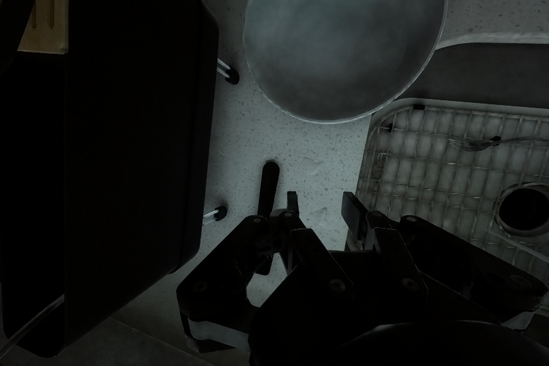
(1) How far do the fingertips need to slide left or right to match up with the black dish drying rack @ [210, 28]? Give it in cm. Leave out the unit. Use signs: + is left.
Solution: +10.1
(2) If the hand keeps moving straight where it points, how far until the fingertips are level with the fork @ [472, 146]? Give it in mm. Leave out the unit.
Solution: 222
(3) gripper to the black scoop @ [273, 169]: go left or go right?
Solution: left
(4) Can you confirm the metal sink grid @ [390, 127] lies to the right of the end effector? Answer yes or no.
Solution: Yes.
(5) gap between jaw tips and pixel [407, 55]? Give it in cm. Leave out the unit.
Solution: 17.9
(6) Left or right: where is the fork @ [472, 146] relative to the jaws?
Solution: right
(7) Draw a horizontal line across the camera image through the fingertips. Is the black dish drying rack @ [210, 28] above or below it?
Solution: Above.
